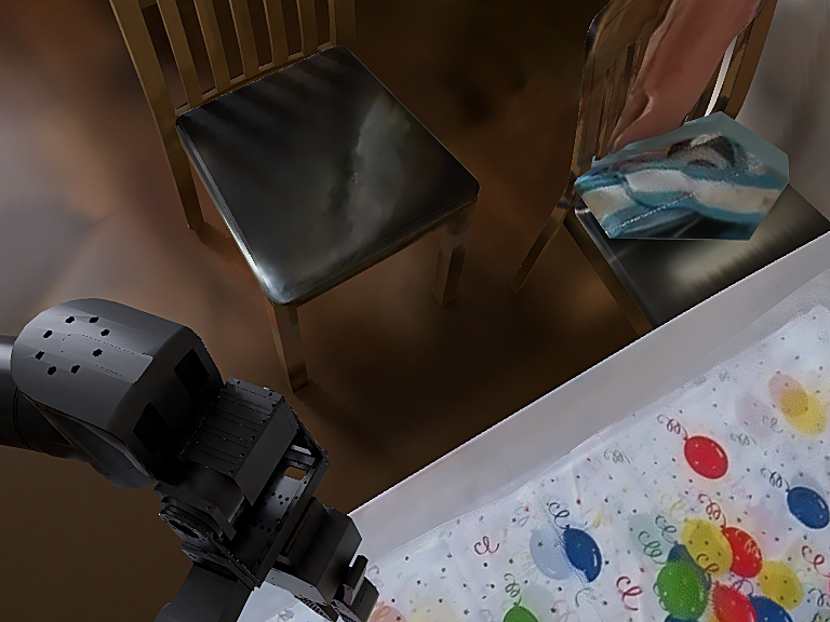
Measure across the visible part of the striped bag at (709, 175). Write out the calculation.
Real size: about 31.1 cm
Edges: (584, 173), (788, 177)
Apparent size = sqrt((788 - 584)^2 + (177 - 173)^2) = 204 px
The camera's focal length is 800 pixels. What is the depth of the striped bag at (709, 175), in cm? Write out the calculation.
Depth = focal length * real size / apparent size = 800 * 31.1 / 204 = 122.0 cm
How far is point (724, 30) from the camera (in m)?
1.21
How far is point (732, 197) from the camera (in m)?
1.24
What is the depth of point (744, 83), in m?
1.35
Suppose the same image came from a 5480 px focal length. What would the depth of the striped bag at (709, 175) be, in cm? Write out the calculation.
Depth = focal length * real size / apparent size = 5480 * 31.1 / 204 = 835.4 cm
